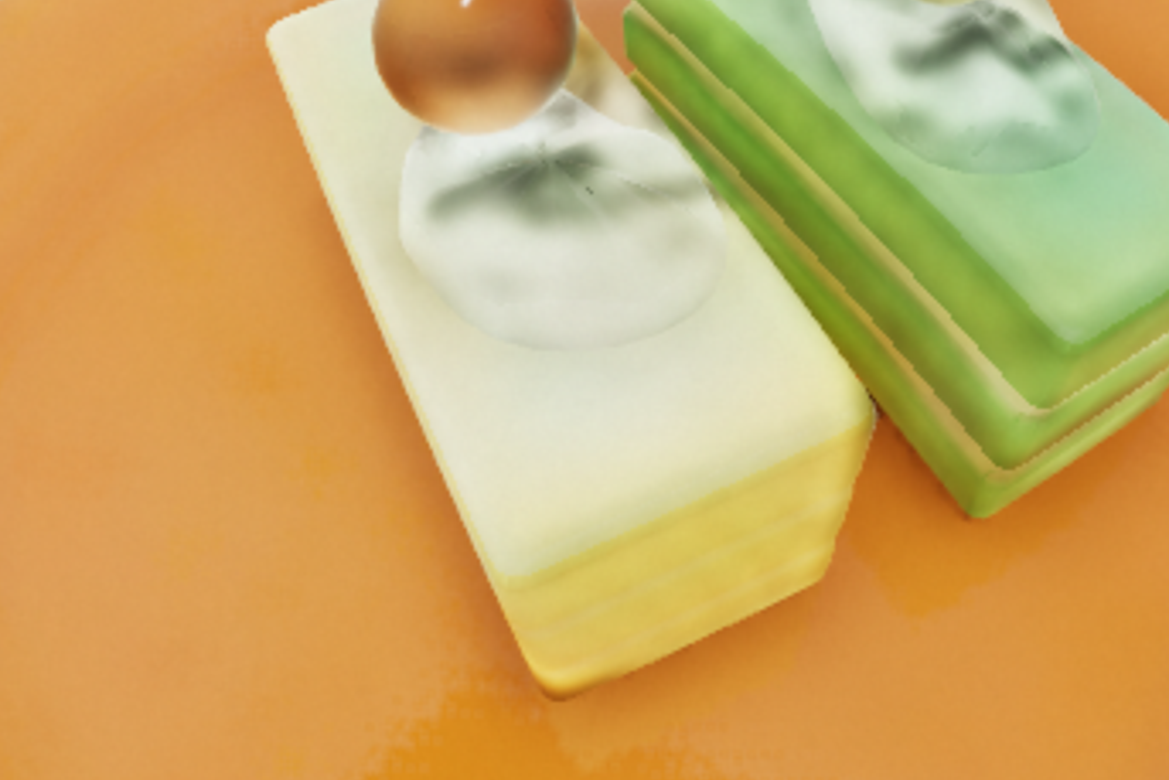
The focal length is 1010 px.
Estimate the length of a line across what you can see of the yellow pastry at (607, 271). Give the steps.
Physical size ≈ 2.7 cm
Edges: (399, 368), (735, 213)
Size in the image = √((735 - 399)² + (368 - 213)²) = 370 px
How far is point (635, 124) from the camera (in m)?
0.08
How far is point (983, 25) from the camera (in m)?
0.07
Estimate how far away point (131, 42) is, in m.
0.12
